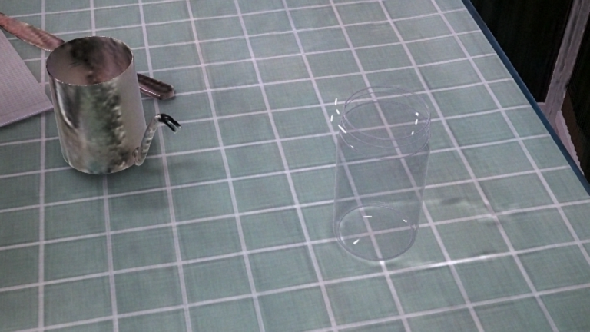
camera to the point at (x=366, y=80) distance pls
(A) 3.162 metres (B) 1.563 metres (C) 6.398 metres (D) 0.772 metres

(D)

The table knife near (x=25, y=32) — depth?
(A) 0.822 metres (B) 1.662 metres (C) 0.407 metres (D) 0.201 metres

(A)

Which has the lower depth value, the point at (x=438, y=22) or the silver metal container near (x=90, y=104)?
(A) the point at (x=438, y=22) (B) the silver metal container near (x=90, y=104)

(B)

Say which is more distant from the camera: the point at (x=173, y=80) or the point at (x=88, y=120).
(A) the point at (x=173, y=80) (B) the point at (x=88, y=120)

(A)

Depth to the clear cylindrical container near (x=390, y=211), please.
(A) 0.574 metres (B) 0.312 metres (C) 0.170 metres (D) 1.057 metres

(A)

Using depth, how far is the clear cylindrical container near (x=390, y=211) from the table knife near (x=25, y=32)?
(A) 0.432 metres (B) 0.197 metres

(A)

